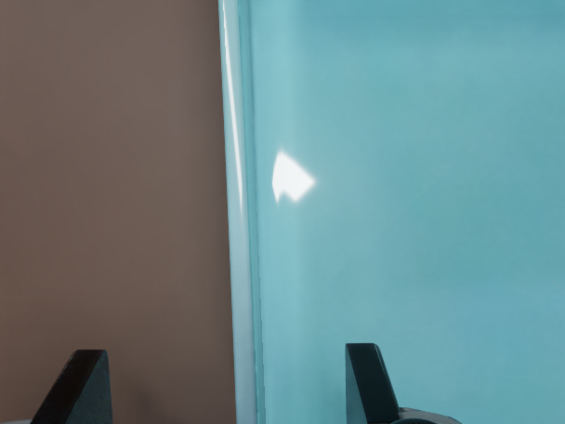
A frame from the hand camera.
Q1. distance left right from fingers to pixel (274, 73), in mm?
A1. 12 millimetres to the right

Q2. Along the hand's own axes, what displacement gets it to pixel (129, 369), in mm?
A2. 36 millimetres to the left; 28 millimetres down; 61 millimetres forward

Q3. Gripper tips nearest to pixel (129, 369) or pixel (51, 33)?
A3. pixel (129, 369)

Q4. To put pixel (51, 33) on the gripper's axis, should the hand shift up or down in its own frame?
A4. up

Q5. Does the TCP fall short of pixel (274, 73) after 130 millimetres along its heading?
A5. no

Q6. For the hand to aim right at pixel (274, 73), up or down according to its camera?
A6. up

